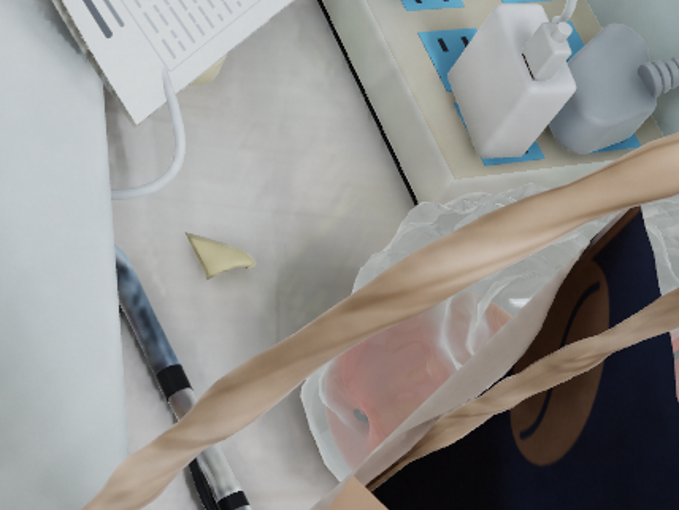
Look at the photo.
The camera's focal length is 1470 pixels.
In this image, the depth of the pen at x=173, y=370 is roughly 52.9 cm.
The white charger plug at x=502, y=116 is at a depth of 60.2 cm.
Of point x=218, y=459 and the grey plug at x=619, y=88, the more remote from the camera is the grey plug at x=619, y=88.
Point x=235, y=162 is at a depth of 61.0 cm.
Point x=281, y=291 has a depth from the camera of 58.2 cm.
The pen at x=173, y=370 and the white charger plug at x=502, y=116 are 17.0 cm apart.
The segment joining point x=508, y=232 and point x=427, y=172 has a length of 54.2 cm.
